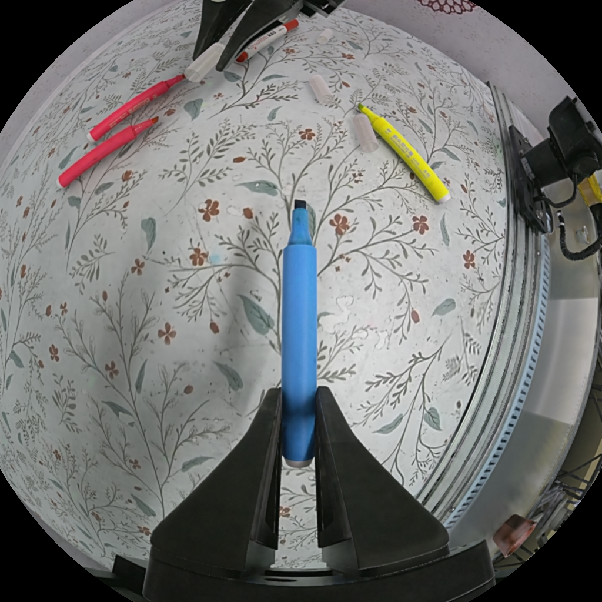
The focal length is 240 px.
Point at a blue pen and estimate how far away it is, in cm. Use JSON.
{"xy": [302, 293], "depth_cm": 9.4}
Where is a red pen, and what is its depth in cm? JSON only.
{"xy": [161, 88], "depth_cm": 14.1}
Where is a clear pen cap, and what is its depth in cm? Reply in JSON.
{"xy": [369, 144], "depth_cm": 17.1}
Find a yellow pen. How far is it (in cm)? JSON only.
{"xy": [415, 160], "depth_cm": 16.5}
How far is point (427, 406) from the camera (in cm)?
17.0
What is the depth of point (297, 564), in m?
0.146
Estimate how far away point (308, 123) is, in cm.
16.9
